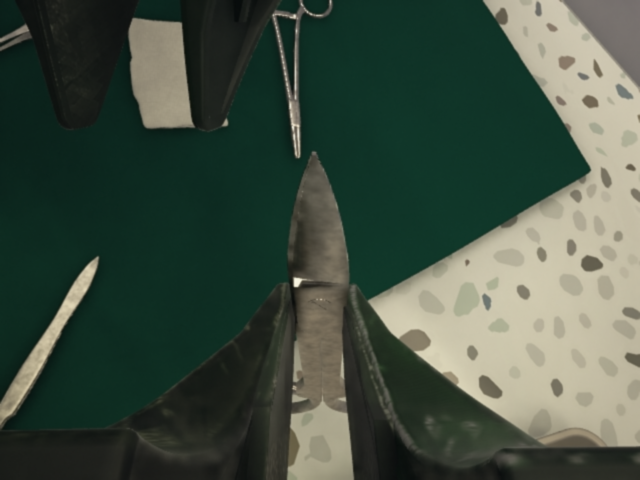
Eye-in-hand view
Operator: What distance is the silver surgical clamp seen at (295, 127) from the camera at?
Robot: about 0.380 m
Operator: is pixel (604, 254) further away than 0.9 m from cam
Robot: no
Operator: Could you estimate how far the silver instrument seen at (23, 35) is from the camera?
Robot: about 0.343 m
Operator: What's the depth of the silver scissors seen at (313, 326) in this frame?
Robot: about 0.135 m
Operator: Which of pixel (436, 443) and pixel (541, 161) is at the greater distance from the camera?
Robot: pixel (541, 161)
